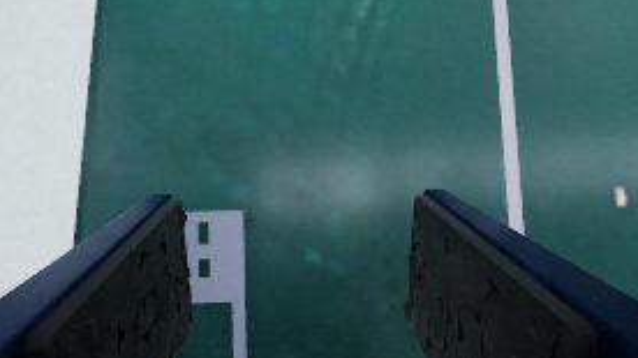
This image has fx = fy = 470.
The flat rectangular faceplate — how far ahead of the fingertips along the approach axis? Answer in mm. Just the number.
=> 37
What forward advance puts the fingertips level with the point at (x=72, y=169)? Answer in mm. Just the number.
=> 40
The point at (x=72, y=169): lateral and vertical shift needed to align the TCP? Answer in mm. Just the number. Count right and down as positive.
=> -59, -11
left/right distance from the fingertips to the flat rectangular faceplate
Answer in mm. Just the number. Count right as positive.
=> -20
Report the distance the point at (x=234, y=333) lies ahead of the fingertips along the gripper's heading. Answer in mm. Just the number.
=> 26
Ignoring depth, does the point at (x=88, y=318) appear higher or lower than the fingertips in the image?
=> lower
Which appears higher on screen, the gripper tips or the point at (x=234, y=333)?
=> the gripper tips
